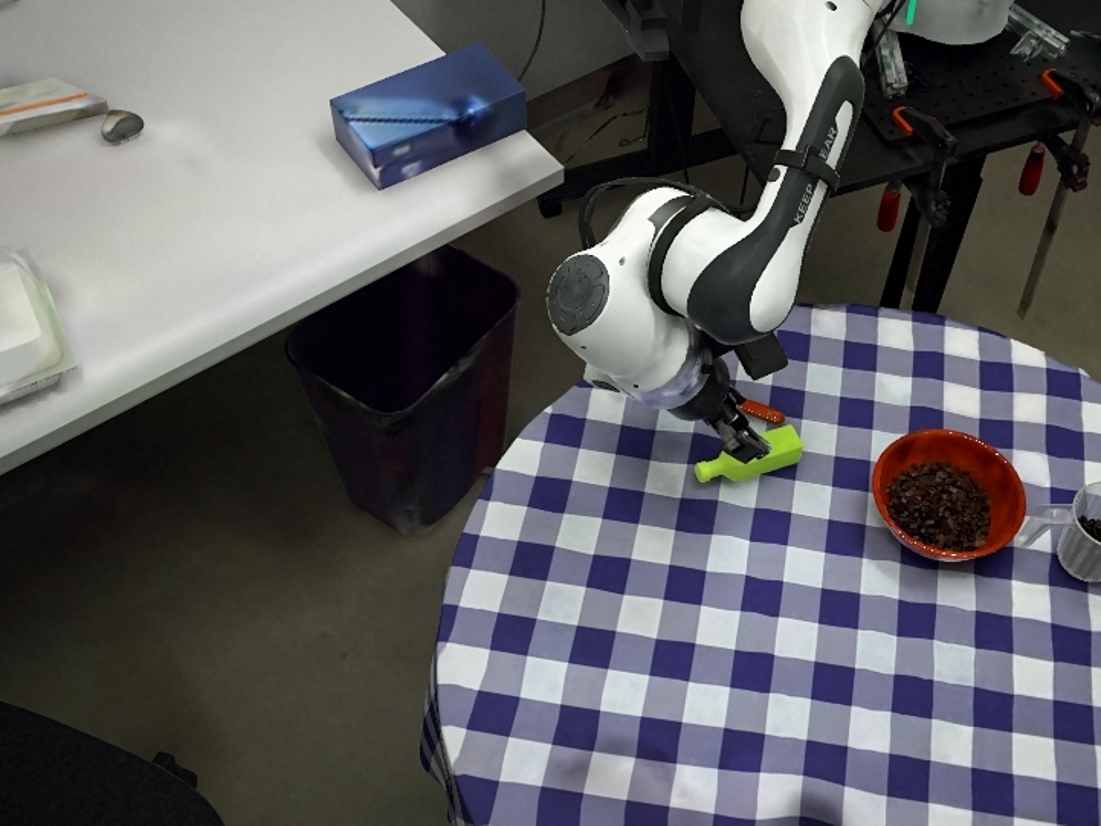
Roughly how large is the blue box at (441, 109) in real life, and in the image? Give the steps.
Real size ≈ 24.1 cm
Edge pixels: (343, 149), (515, 80)
Size in pixels = √((515 − 343)² + (149 − 80)²) = 185 px
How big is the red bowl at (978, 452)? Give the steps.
Real size ≈ 16.4 cm
Edge pixels: (873, 495), (1025, 495)
Size in pixels = 1025 − 873 = 152 px
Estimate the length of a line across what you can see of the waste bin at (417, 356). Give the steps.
Real size ≈ 33.8 cm
Edge pixels: (326, 445), (514, 347)
Size in pixels = √((514 − 326)² + (445 − 347)²) = 212 px
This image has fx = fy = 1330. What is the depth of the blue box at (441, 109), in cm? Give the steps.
Depth = focal length × real size / size in pixels = 1330 × 24.1 / 185 = 173.3 cm
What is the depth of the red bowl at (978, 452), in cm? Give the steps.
Depth = focal length × real size / size in pixels = 1330 × 16.4 / 152 = 143.5 cm
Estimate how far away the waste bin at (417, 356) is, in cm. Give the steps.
Depth = focal length × real size / size in pixels = 1330 × 33.8 / 212 = 212.0 cm
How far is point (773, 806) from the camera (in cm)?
125.6
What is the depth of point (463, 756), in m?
1.269
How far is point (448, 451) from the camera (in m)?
2.139
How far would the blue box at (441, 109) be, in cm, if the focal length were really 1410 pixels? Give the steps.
Depth = focal length × real size / size in pixels = 1410 × 24.1 / 185 = 183.7 cm
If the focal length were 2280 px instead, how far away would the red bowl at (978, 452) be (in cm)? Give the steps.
Depth = focal length × real size / size in pixels = 2280 × 16.4 / 152 = 246.0 cm
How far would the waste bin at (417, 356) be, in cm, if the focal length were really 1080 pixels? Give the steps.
Depth = focal length × real size / size in pixels = 1080 × 33.8 / 212 = 172.2 cm
